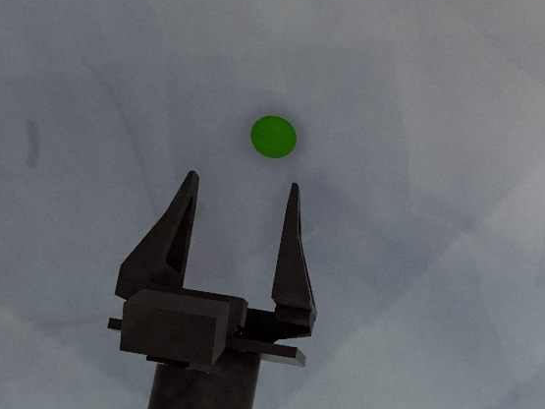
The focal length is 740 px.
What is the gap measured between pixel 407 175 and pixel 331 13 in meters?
0.118

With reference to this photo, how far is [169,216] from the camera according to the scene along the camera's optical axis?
0.422 m

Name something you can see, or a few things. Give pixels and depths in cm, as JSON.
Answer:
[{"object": "small green disc", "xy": [266, 129], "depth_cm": 47.5}]

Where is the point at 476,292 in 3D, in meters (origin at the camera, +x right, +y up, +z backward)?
(0.146, -0.063, -0.520)

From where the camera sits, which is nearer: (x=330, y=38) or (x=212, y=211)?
(x=330, y=38)

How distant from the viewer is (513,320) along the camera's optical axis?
52.6 centimetres

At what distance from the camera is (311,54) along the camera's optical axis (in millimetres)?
451

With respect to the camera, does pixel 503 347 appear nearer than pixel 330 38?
No

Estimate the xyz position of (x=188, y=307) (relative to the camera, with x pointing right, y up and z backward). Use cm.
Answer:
(-3.7, -4.5, -32.6)

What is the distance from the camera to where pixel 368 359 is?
57.4 centimetres

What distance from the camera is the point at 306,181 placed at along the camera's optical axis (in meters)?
0.499

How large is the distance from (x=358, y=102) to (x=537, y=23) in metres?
0.114

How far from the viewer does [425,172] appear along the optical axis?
1.567 feet

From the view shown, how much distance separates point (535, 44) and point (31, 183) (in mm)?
361

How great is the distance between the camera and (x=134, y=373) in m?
0.635

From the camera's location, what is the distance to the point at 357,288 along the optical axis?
539mm

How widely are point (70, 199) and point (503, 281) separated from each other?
0.319 metres
